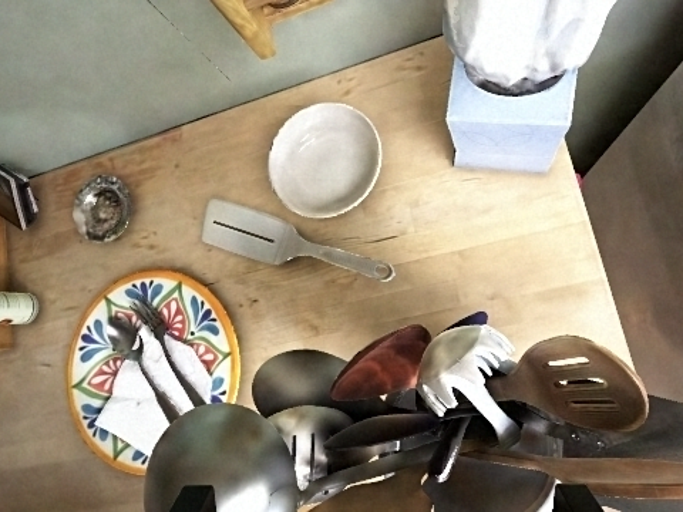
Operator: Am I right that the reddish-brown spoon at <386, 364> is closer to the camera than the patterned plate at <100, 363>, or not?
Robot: yes
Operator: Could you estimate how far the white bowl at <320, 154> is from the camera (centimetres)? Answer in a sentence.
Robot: The distance between the camera and the white bowl at <320, 154> comes out to 56.1 centimetres.
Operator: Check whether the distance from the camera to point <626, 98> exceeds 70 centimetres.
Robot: yes
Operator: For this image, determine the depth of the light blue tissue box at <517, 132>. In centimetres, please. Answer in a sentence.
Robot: The light blue tissue box at <517, 132> appears at a camera distance of 38.6 centimetres.
